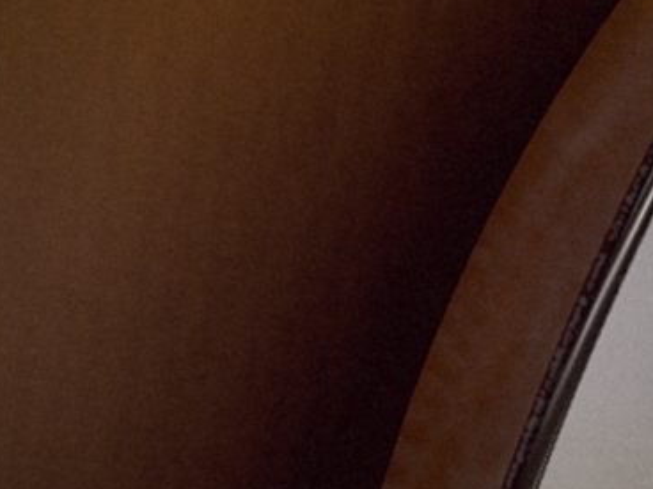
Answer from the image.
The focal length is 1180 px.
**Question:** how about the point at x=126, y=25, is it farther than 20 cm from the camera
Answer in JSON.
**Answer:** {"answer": false}

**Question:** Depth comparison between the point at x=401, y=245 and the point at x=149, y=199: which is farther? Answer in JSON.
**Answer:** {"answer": "point at x=401, y=245"}

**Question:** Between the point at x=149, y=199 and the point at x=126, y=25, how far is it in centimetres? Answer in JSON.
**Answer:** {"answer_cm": 1.2}

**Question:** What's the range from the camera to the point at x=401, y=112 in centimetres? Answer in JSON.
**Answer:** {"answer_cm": 9.6}

